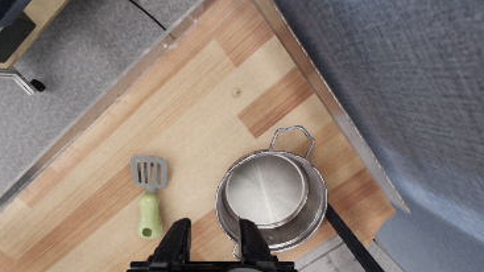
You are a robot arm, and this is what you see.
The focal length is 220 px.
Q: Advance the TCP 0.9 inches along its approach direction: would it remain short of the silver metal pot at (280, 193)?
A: Yes.
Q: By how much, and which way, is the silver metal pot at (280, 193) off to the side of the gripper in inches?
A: 2.5 inches to the right.
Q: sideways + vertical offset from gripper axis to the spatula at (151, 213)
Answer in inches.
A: 2.5 inches to the left / 0.4 inches down.
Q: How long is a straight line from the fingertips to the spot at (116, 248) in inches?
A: 5.5 inches.
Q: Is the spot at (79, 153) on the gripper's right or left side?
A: Left.
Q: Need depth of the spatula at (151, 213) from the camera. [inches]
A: 8.5 inches.
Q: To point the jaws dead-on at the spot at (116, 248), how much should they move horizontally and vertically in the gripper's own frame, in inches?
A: 4.4 inches to the left / 2.6 inches down.
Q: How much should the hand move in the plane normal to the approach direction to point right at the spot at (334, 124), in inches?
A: 4.3 inches to the right / 2.8 inches up.
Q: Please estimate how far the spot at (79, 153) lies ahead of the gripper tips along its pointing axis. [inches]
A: 2.2 inches.
